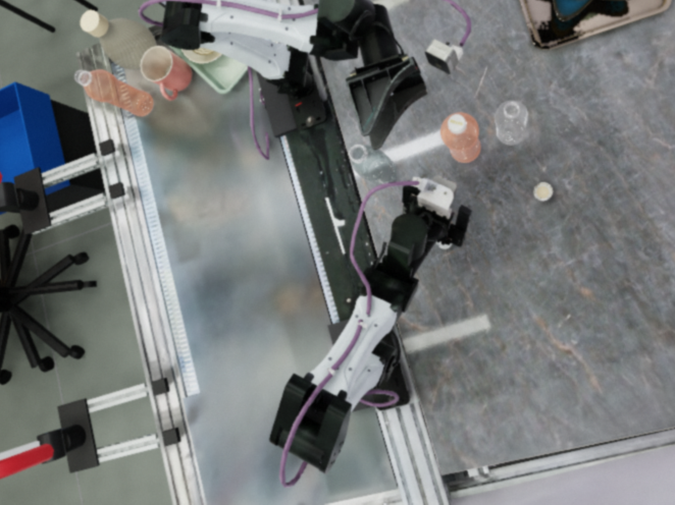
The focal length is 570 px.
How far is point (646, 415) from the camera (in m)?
1.032
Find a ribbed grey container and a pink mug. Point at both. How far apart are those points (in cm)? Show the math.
Ribbed grey container: at (137, 41), depth ≈ 129.2 cm
Pink mug: at (160, 65), depth ≈ 134.5 cm
Gap across the image ≈ 5.5 cm
Depth gap = 134.5 - 129.2 = 5.3 cm
Straight-line distance = √(gap across the image² + depth gap²) = √(5.5² + 5.3²) = 7.6 cm
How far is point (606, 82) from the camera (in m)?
1.105
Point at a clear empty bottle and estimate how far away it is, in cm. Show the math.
Position in the image: (509, 121)
Edge pixels: (495, 122), (526, 122)
Size in pixels = 526 - 495 = 31 px
Physical size ≈ 5.3 cm
Distance from the camera = focal length · physical size / size in pixels = 570 · 5.3 / 31 = 97.5 cm
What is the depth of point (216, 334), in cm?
127.4
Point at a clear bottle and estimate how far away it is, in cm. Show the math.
Position in the image: (366, 163)
Edge pixels: (360, 176), (384, 152)
Size in pixels = √((384 - 360)² + (176 - 152)²) = 34 px
Physical size ≈ 6.5 cm
Distance from the camera = focal length · physical size / size in pixels = 570 · 6.5 / 34 = 109.0 cm
